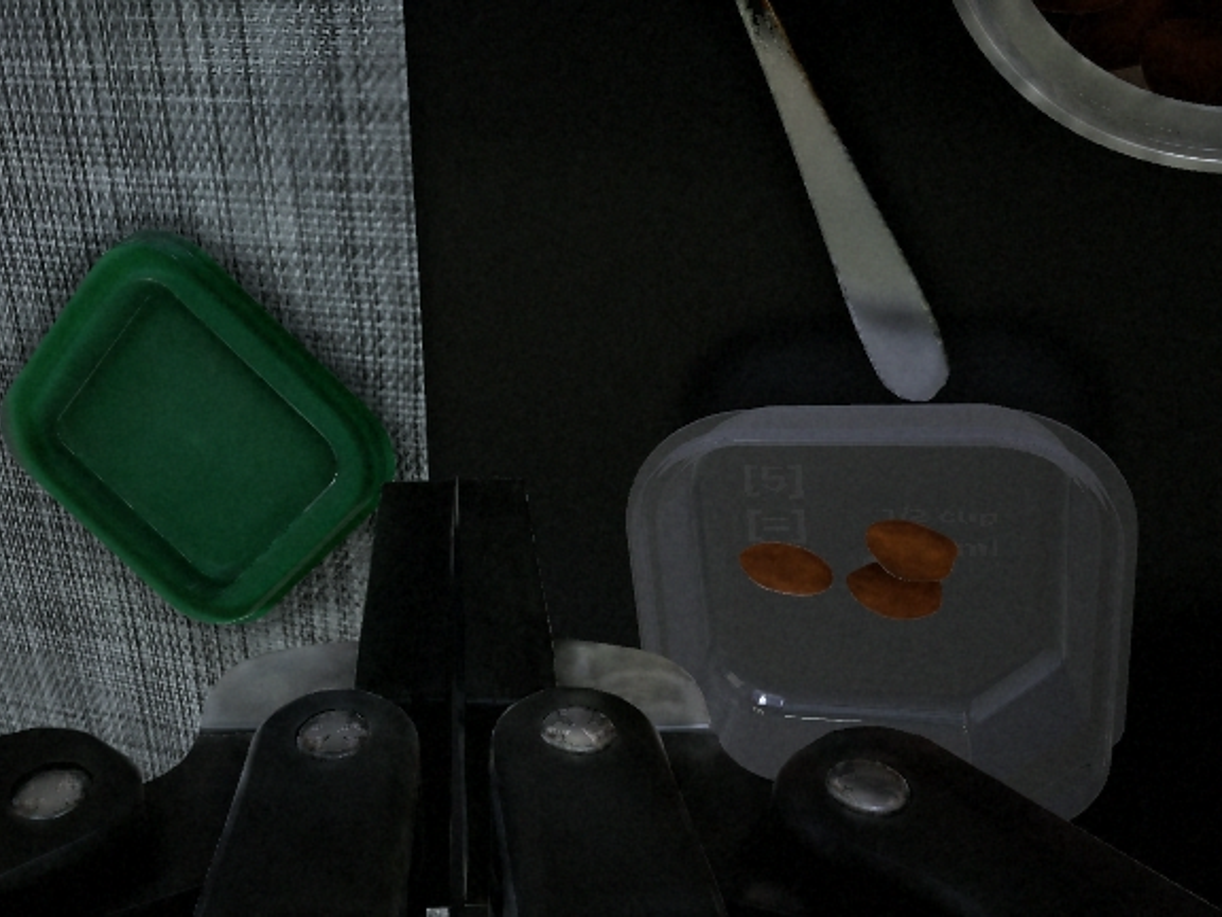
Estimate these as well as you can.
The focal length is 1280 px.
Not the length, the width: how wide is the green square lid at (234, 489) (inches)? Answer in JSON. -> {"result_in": 3.5}
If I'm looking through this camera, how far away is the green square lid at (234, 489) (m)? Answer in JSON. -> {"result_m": 0.321}
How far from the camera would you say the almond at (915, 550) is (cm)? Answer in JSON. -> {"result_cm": 26.0}
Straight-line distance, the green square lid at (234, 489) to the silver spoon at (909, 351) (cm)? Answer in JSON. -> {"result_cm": 16.4}
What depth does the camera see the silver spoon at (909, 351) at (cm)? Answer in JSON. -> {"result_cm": 24.7}
